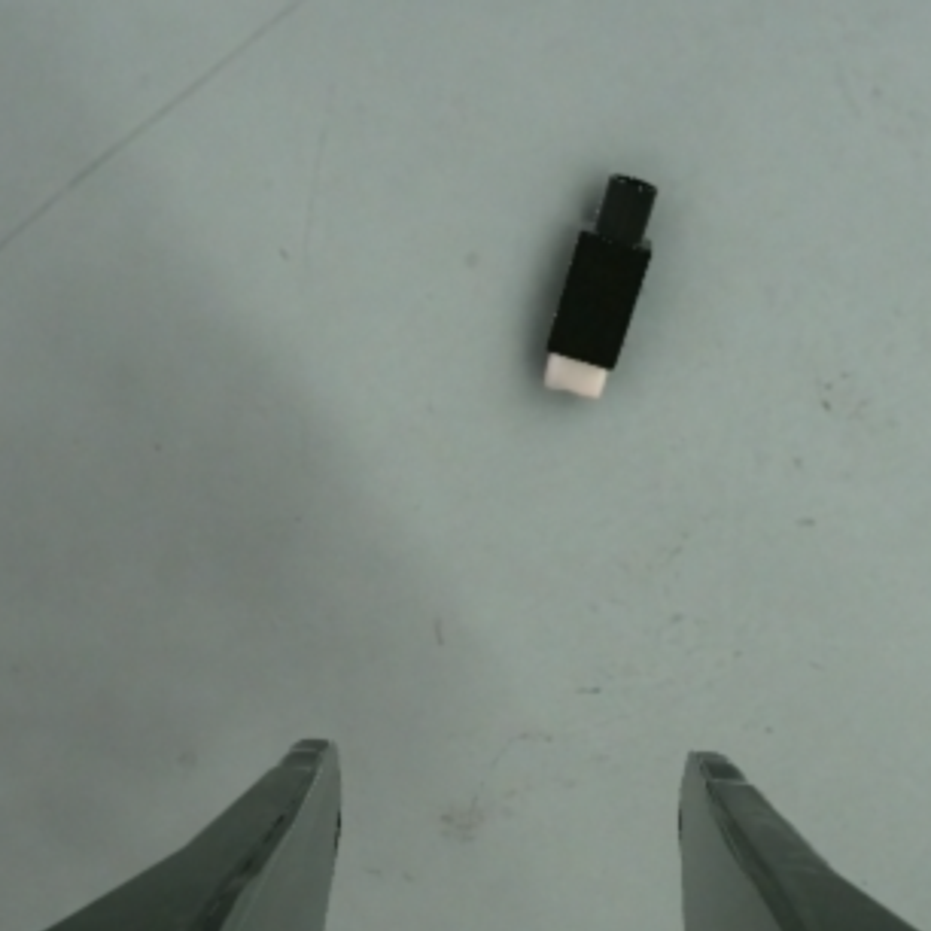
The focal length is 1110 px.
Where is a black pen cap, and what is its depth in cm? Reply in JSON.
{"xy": [616, 296], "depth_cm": 20.3}
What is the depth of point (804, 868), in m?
0.104
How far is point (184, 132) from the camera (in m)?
0.210
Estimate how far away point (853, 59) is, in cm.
19.3
